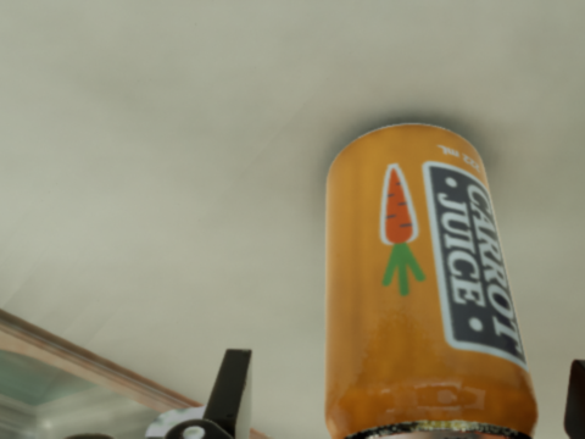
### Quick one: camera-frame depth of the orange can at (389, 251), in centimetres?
Around 15.9 centimetres.

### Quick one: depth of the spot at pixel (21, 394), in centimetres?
Around 70.3 centimetres.

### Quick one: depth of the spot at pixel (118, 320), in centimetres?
Around 31.3 centimetres.

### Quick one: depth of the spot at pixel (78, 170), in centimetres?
Around 22.0 centimetres.

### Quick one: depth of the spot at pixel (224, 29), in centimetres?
Around 17.0 centimetres.

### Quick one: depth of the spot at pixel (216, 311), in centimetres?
Around 30.1 centimetres.

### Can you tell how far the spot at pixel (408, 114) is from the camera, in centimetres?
Around 19.1 centimetres.

